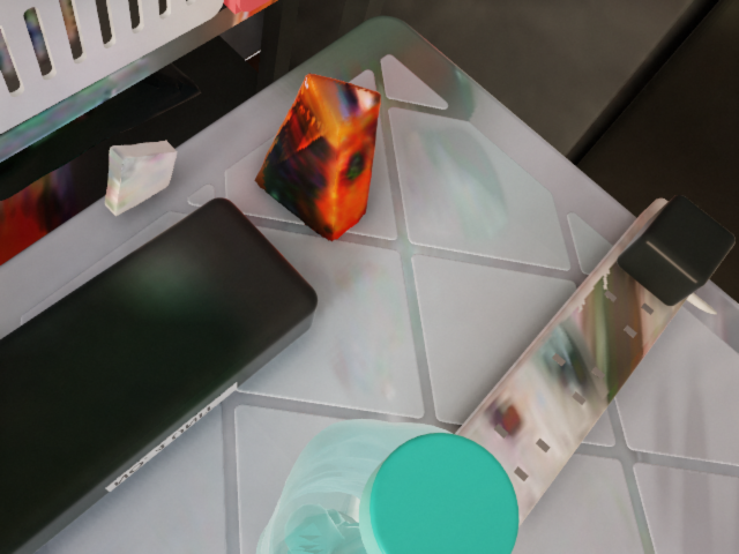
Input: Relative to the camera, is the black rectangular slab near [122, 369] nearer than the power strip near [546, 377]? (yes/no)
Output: Yes.
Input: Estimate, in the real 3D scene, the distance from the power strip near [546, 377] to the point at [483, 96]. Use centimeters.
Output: The distance is about 21.6 centimetres.
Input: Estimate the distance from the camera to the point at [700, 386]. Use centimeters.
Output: The camera is 42.6 centimetres from the point at [700, 386].
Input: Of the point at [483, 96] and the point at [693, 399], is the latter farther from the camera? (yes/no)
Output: No.
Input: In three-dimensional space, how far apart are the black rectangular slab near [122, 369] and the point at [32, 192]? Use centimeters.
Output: Around 68.7 centimetres, point to point.
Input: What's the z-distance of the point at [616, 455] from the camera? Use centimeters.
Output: Roughly 39.9 centimetres.
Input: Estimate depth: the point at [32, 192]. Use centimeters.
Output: Close to 91.3 centimetres.
